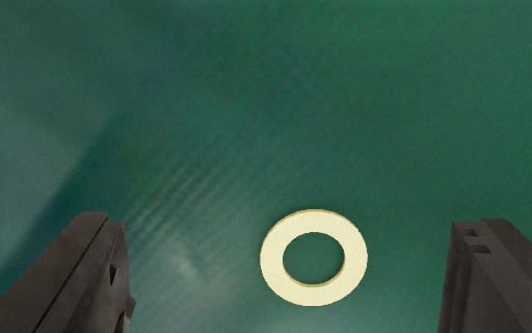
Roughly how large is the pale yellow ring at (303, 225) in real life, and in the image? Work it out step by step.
Physical size ≈ 2.3 cm
Edges: (261, 257), (366, 257)
Size in the image = 366 - 261 = 105 px
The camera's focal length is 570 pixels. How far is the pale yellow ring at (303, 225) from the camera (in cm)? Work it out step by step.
Distance = focal length * physical size / size in the image = 570 * 2.3 / 105 = 12.5 cm
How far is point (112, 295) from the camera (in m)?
0.066
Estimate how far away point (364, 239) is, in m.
0.127
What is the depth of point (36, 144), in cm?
11.9
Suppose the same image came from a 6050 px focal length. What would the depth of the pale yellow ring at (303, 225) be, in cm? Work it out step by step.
Distance = focal length * physical size / size in the image = 6050 * 2.3 / 105 = 132.5 cm
